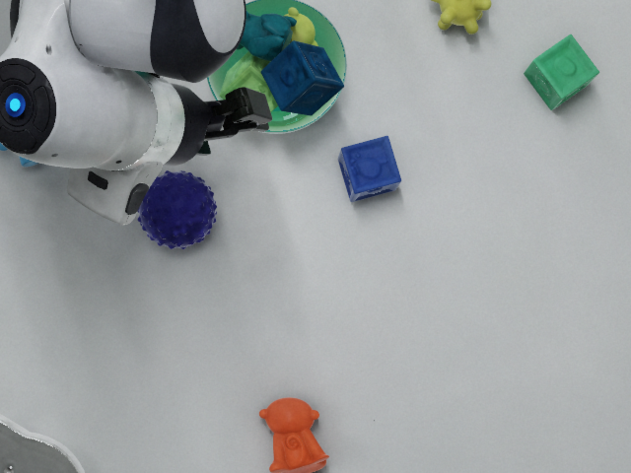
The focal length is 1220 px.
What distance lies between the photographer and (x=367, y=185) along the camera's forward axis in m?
1.321

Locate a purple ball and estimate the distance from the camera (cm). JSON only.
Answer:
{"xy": [178, 222], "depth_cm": 128.0}

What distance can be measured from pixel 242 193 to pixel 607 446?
1.619ft

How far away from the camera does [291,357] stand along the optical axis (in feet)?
4.410

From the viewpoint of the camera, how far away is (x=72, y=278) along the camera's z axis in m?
1.346

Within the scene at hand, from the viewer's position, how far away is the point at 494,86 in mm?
1400

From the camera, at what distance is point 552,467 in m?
1.340

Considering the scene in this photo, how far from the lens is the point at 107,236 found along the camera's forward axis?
1.354m

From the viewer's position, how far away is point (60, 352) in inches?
52.50

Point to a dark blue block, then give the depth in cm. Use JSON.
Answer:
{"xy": [303, 71], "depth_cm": 126.6}

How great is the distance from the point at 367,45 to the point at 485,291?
312 mm

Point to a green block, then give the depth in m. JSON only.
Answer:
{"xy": [562, 64], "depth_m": 1.351}

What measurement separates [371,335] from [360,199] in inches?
6.01

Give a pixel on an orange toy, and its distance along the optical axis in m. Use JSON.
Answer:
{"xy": [297, 414], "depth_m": 1.300}

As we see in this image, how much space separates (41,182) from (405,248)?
0.413 m

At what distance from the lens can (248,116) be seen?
1.101 metres

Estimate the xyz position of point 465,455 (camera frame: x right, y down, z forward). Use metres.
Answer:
(0.165, 0.241, 1.337)

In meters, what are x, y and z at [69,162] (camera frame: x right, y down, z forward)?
(-0.189, -0.057, 0.936)
